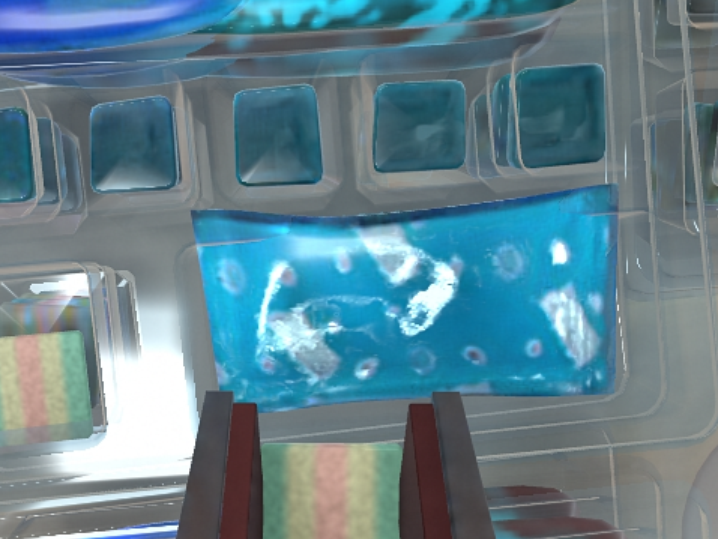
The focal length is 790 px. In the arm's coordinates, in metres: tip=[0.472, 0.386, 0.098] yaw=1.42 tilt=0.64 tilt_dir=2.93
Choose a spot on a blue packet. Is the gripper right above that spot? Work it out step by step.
Blue packet: at (428, 314)
Going straight down, the gripper lands at: (316, 375)
Gap right in the picture ≈ 0.020 m
Gap up in the picture ≈ 0.013 m
Picture right, in the arm's axes = (cos(yaw), sin(yaw)) = (cos(1.42), sin(1.42)) = (0.150, 0.989)
Picture up, in the arm's axes = (-sin(yaw), cos(yaw)) = (-0.989, 0.150)
Move = gap right * picture right + gap up * picture up = 0.020 * (0.150, 0.989) + 0.013 * (-0.989, 0.150) = (-0.010, 0.022) m
Goal = tip + move = (0.472, 0.386) + (-0.010, 0.022) = (0.462, 0.408) m
Distance to move = sqrt((-0.010)^2 + 0.022^2) = 0.024 m
Lined up (within 0.02 m)? 0.024 >= 0.02, so no
